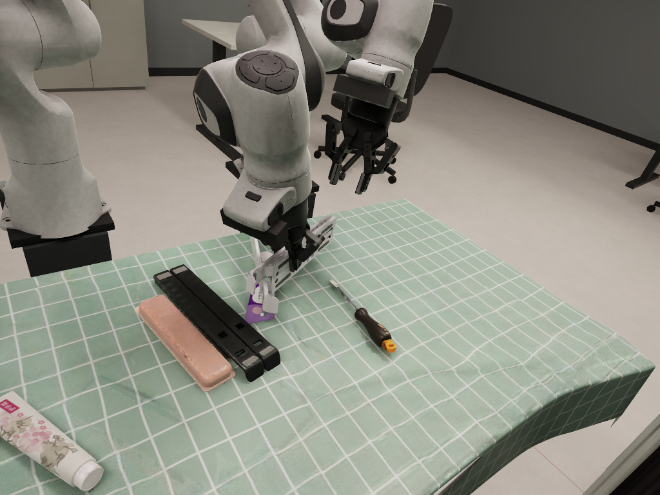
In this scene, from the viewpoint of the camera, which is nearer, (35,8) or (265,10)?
(265,10)

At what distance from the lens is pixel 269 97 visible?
1.501 ft

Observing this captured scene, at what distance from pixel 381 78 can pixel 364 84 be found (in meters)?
0.030

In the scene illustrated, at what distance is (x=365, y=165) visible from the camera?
739 millimetres

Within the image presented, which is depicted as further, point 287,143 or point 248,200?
point 248,200

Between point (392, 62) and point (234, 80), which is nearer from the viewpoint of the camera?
point (234, 80)

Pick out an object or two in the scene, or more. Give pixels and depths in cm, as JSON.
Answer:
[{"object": "black folding stand", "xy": [222, 332], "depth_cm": 66.0}, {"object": "pink rounded block", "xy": [187, 340], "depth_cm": 63.0}]

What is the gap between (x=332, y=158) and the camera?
2.491ft

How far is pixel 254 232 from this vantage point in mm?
566

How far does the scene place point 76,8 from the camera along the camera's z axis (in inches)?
26.40

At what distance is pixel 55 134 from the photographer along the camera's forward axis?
71.6cm

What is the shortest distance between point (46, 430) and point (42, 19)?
57.4 centimetres

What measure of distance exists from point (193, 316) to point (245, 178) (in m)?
0.252

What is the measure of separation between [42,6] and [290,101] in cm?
45.4

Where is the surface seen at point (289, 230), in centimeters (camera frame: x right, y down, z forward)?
(-6.1, -2.5, 64.2)

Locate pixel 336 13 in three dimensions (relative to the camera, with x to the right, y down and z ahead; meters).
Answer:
(0.011, -0.377, 0.695)

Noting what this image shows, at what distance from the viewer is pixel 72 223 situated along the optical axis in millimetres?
800

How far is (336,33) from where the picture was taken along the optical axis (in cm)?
70.5
